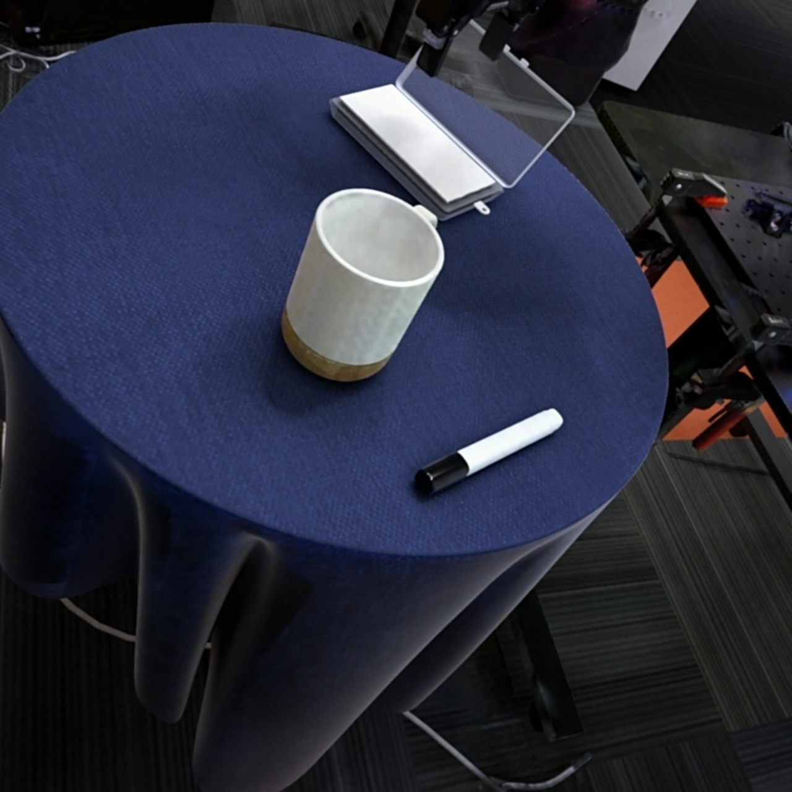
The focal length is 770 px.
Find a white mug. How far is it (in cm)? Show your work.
Location: (382, 265)
Endpoints: (331, 379), (393, 196)
Apparent size = sqrt((393 - 331)**2 + (379 - 196)**2) = 193 px
Actual size ~ 13.2 cm
Depth = focal length * actual size / apparent size = 770 * 13.2 / 193 = 52.7 cm
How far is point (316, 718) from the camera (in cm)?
69.5
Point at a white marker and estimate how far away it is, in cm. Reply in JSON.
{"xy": [491, 450], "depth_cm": 55.4}
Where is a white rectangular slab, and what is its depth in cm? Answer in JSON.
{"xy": [403, 120], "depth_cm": 75.9}
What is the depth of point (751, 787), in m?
1.332
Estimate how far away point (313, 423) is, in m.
0.536
